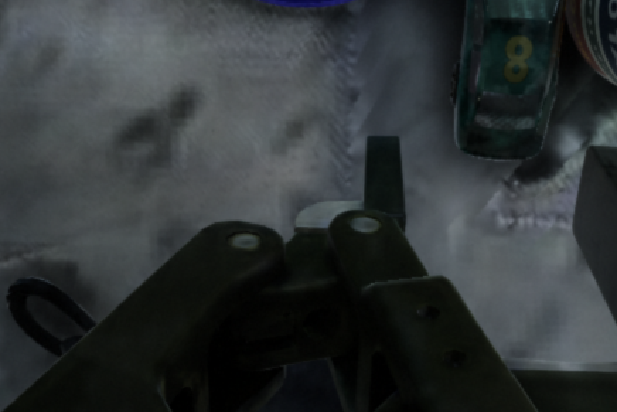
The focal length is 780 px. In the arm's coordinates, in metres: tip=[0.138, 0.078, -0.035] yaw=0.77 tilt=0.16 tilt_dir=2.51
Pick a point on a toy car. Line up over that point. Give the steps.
Toy car: pixel (507, 72)
Spot straight below the gripper: (468, 138)
Gap right in the image ≈ 0.008 m
Gap up in the image ≈ 0.019 m
Image right, in the arm's axes = (cos(yaw), sin(yaw)) = (cos(0.77), sin(0.77)) = (0.718, 0.696)
Image up, in the arm's axes = (-sin(yaw), cos(yaw)) = (-0.696, 0.718)
Move = gap right · image right + gap up · image up = 0.008 · (0.718, 0.696) + 0.019 · (-0.696, 0.718) = (-0.007, 0.019) m
Goal = tip + move = (0.138, 0.078) + (-0.007, 0.019) = (0.131, 0.097) m
Distance to move = √((-0.007)² + 0.019²) = 0.02025 m
Already lined up (within 0.02 m)? 0.02025 ≥ 0.02, so no
